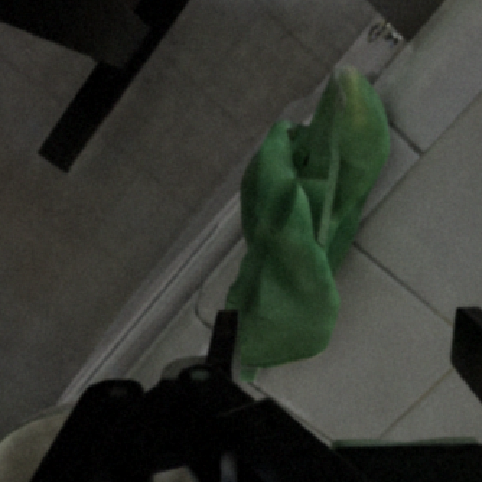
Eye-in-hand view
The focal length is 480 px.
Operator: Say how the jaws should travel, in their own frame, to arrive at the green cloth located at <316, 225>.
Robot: Go 0.2 cm left, 1.7 cm up and 7.2 cm forward.
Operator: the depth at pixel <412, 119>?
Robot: Its depth is about 26.4 cm.
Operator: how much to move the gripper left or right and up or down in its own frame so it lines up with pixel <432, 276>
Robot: The alignment correction needed for pixel <432, 276> in gripper coordinates is 7.6 cm right and 2.8 cm down.
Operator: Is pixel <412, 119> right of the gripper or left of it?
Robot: Pretty sure it's right.
